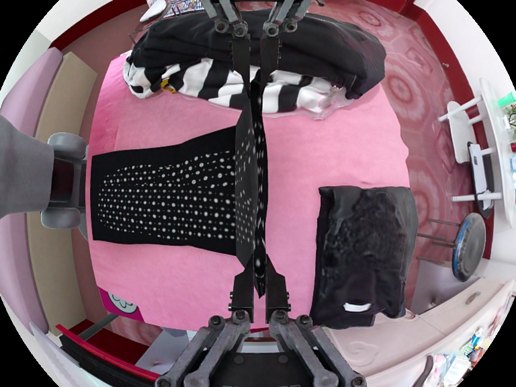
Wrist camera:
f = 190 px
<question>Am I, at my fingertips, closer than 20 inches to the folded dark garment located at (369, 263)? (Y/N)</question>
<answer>Y.</answer>
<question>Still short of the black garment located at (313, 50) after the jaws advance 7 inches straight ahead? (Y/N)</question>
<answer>Y.</answer>
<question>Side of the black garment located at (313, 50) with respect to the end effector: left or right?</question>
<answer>Right.</answer>
